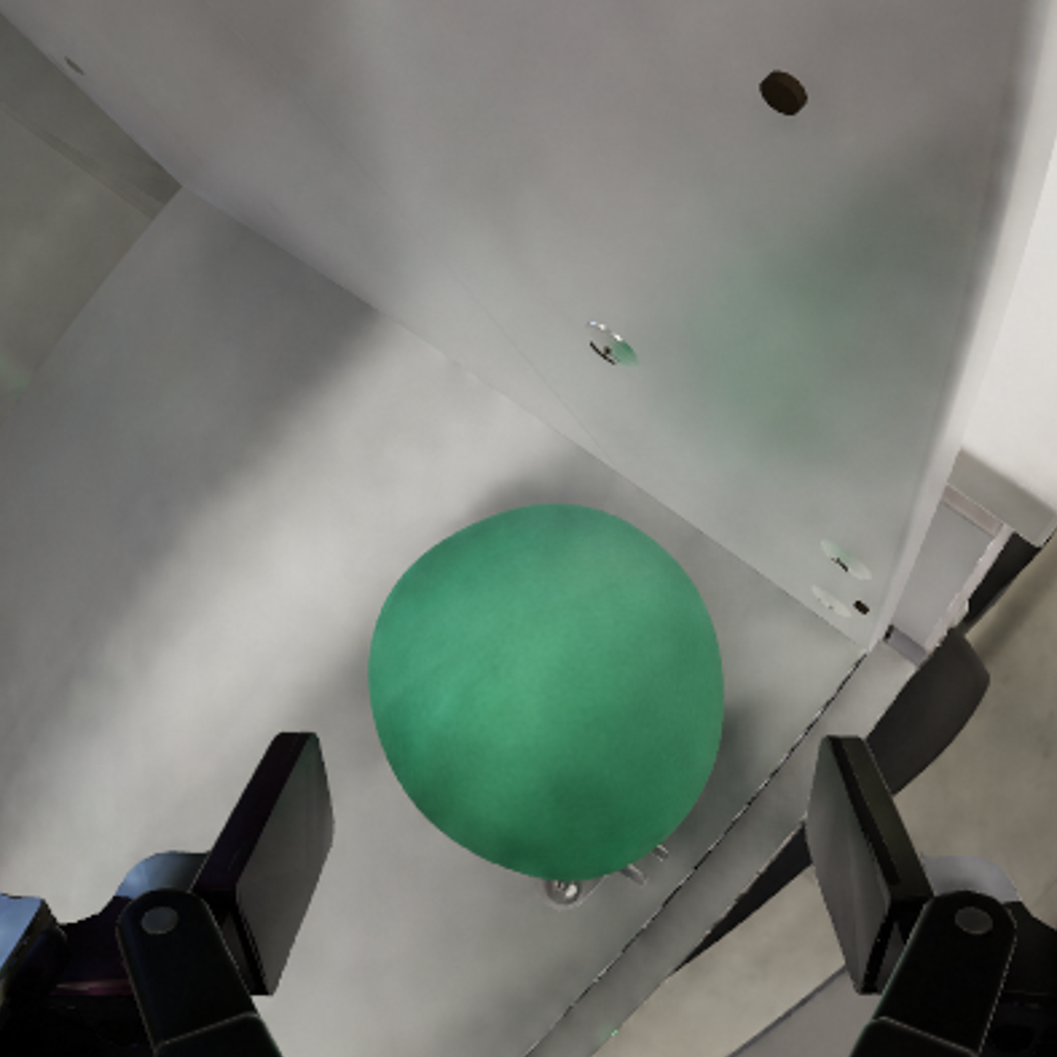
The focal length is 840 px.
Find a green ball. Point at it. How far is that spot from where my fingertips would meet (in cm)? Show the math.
Where the fingertips would meet: at (569, 755), depth ≈ 13.9 cm
Green ball: at (564, 650), depth ≈ 12.0 cm
Ahead = object depth − fingertip depth = 12.0 − 13.9 = -1.9 cm
Right of the fingertips ≈ -0.1 cm
Down from the fingertips ≈ -1.9 cm
Straight-line distance = √(ahead² + right² + down²) = √((-1.9)² + (-0.1)² + (-1.9)²) = 2.7 cm
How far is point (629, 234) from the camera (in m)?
0.072
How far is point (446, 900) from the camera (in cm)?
17.2
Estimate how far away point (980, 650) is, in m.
0.876
